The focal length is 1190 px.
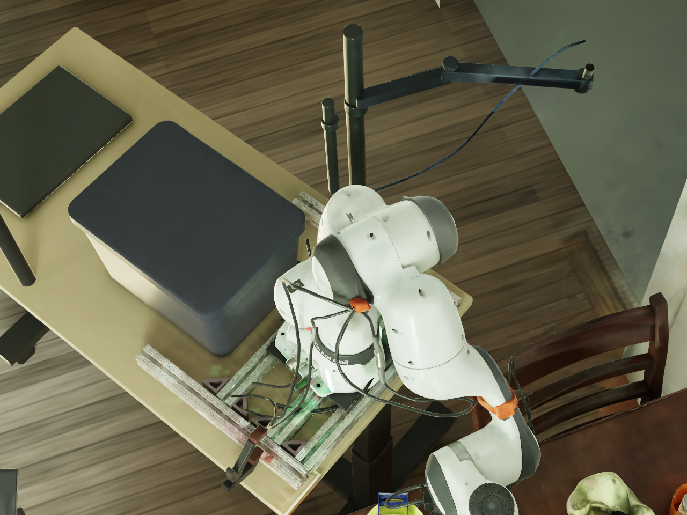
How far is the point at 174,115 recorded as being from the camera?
8.828 ft

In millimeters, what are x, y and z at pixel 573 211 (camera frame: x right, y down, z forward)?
(665, -134, 3428)

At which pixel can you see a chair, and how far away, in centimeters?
[633,330], 222.8 centimeters

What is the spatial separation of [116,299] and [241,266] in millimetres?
380

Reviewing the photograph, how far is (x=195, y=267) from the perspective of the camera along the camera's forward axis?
2.207 m

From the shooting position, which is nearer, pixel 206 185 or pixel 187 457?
pixel 206 185

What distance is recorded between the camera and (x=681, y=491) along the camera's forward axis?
2.156m

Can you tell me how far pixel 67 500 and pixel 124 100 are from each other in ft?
3.481

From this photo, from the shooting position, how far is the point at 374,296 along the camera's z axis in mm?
1664

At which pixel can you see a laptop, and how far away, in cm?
(66,125), 265.7 cm

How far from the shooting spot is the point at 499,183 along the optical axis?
348.7cm

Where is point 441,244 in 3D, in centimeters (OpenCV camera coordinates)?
(14.0, -1.9, 168.5)

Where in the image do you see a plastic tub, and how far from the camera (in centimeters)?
[144, 205], 228.1 centimeters

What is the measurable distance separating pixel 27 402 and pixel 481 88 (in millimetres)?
1640

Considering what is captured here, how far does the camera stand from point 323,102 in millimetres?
2089

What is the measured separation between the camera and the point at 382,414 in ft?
7.957

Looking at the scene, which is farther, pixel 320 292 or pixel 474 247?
pixel 474 247

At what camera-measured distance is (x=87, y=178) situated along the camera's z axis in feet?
8.558

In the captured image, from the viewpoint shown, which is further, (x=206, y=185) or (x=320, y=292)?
(x=206, y=185)

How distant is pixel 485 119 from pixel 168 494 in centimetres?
139.0
